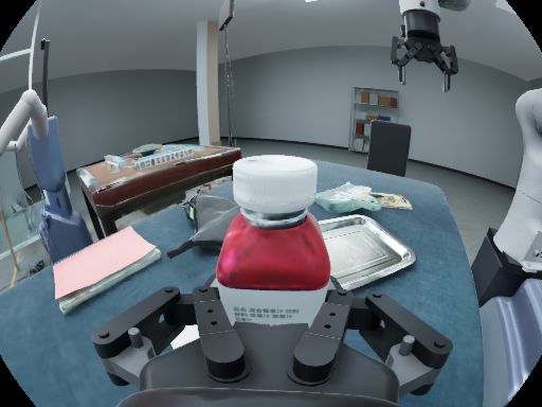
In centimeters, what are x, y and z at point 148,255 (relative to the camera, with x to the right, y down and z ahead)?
(-21.5, 9.2, 32.6)

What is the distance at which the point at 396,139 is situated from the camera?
1332mm

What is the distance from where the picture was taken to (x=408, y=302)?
24.0cm

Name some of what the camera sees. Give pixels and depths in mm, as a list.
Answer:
- gray cloth pouch (217,222): 384 mm
- green dustpan (349,192): 529 mm
- spiral notebook (129,248): 338 mm

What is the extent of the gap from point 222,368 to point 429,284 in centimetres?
35.7

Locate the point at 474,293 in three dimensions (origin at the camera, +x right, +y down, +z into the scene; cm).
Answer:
(34.3, 15.1, 22.0)

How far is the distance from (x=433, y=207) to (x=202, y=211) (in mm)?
652

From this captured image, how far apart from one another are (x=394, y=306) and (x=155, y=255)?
363 mm

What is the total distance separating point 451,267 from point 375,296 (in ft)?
1.15

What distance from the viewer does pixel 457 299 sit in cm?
22.0

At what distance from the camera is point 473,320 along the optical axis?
0.578 feet

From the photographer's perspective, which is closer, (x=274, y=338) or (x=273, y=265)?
(x=274, y=338)

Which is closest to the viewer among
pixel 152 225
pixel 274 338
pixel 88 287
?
pixel 274 338

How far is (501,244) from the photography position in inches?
10.93

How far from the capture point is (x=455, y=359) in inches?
5.41

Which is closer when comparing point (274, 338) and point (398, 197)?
point (274, 338)

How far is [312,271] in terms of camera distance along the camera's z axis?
0.09m

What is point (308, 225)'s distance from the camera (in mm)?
103
